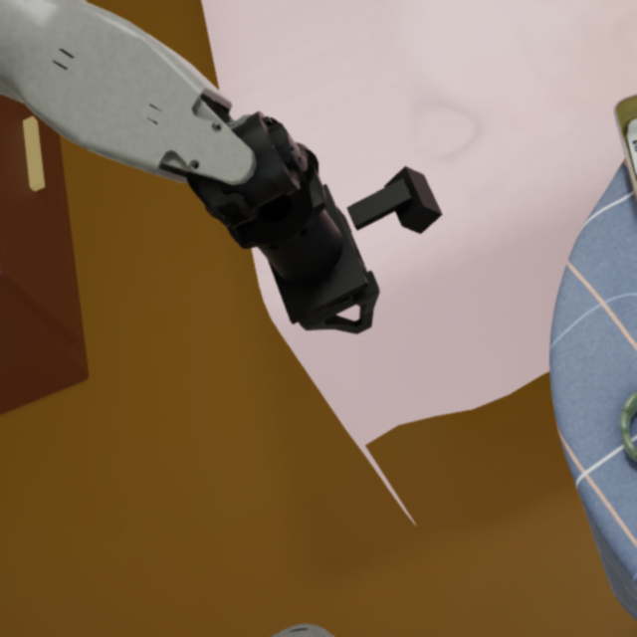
The pink tin box at (623, 108) is how far from the camera?
Looks like 48.6 inches.

what is distance of the spot at pixel (237, 219) to the camera
Maybe 40.3 inches.

How far away does the green jade bracelet at (632, 398) sit from the point where this was shot?
I'd say 44.4 inches.

distance camera the spot at pixel (96, 65)
Roughly 39.2 inches from the viewpoint.

Looking at this photo, what's the depth of the spot at pixel (297, 153)?
That's 40.0 inches.

So how far away from us is the spot at pixel (229, 205) in this picture?
It's 39.8 inches away.

the camera and the spot at pixel (161, 76) more than 80 inches apart? Answer yes or no.
No.

